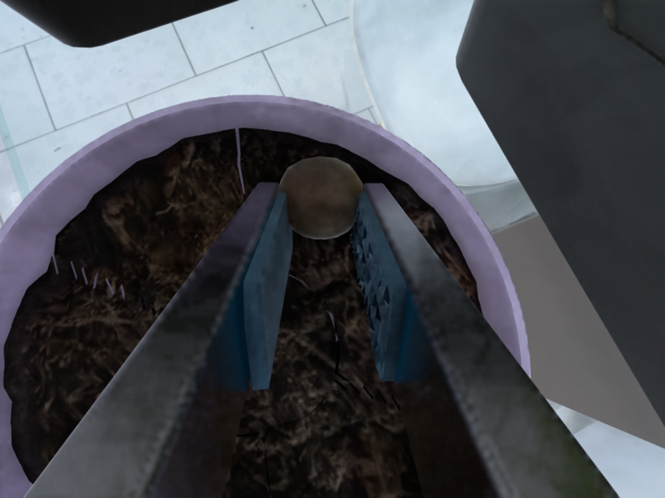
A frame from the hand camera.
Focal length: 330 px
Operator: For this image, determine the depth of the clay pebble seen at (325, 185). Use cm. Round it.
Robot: Roughly 8 centimetres from the viewpoint.
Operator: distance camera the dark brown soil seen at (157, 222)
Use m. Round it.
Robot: About 0.11 metres.
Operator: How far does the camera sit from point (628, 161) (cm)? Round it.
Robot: Close to 11 centimetres.
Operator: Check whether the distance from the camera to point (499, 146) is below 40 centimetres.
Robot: yes
